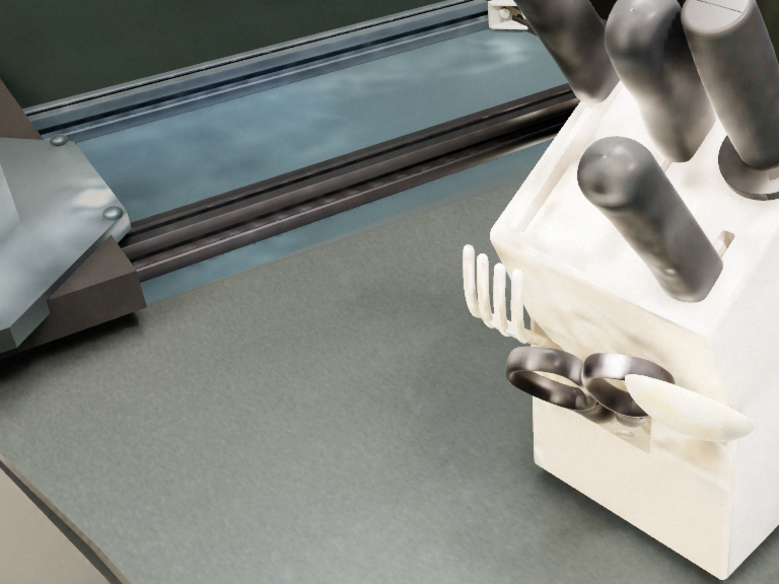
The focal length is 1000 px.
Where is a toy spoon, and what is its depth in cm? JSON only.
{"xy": [661, 403], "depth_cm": 22.1}
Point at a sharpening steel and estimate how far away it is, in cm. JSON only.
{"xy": [733, 73], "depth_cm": 20.0}
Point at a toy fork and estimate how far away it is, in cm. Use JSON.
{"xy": [520, 336], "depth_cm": 26.7}
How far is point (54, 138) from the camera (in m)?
0.478
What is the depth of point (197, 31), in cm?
60.2
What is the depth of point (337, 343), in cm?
39.8
